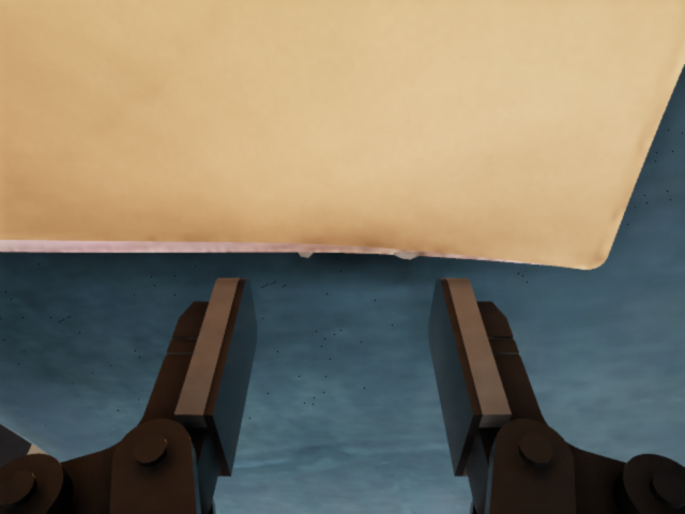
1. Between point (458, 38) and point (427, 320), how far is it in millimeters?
~88 millimeters
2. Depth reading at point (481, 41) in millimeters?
~81 millimeters
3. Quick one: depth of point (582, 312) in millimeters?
~145 millimeters
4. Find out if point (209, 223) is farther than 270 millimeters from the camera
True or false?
false
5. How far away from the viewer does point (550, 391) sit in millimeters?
~177 millimeters
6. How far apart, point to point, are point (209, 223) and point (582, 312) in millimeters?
~109 millimeters
